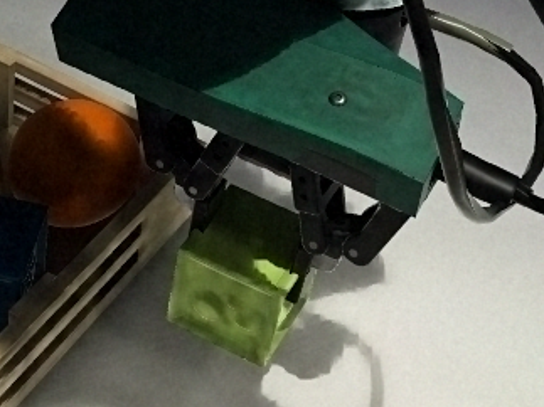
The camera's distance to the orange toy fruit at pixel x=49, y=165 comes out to 59.4 centimeters.
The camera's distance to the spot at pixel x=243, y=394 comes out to 58.3 centimeters.
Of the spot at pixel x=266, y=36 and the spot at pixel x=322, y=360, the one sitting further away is the spot at pixel x=322, y=360.
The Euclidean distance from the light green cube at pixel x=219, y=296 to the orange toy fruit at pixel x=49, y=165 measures 12.5 centimeters.
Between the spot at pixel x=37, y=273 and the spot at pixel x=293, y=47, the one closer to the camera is the spot at pixel x=293, y=47.
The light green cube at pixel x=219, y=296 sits 53.5 centimeters from the camera.
